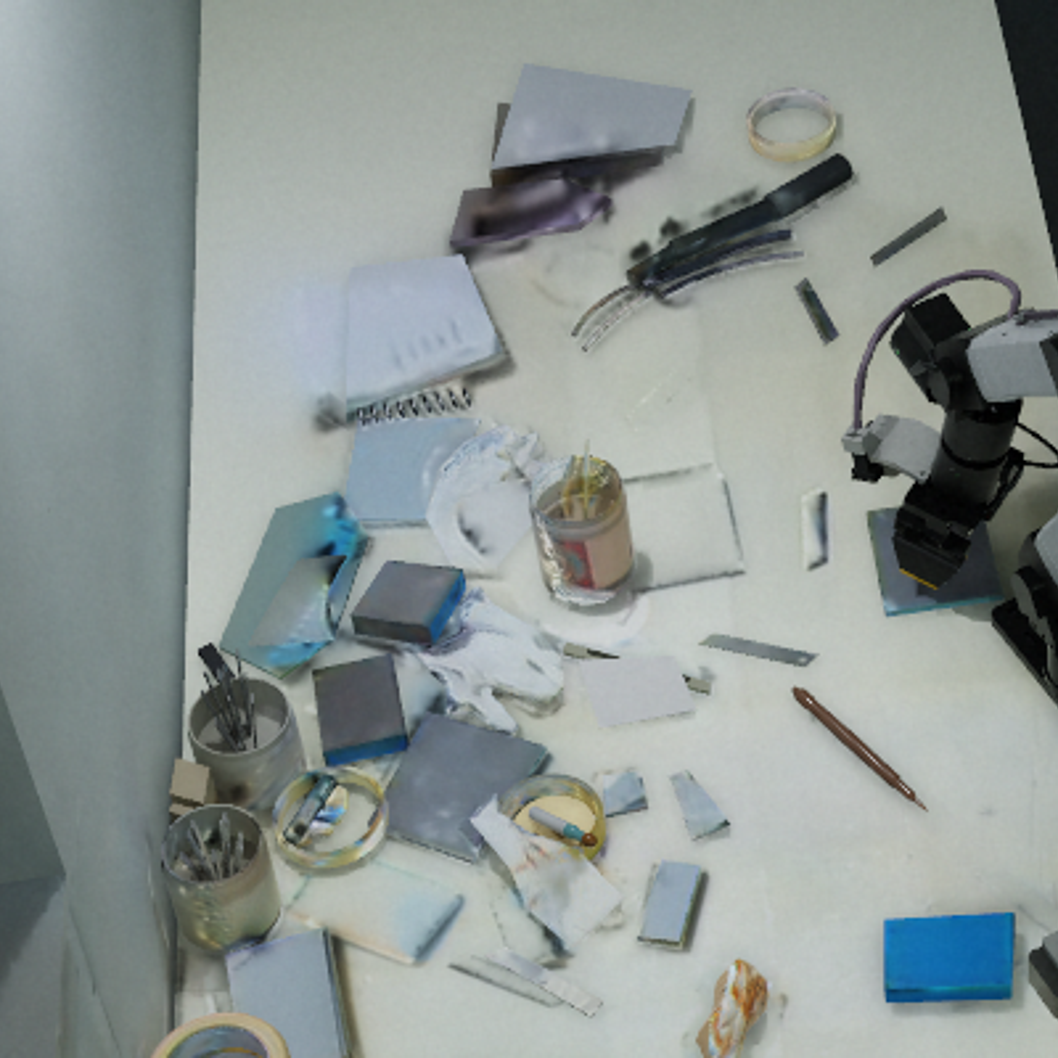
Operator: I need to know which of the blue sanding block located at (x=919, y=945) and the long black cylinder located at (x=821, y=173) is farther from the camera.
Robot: It's the long black cylinder.
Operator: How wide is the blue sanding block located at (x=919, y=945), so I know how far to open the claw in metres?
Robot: It's about 0.10 metres across.
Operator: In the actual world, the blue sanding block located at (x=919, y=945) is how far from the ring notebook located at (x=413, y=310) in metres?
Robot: Roughly 0.86 metres.
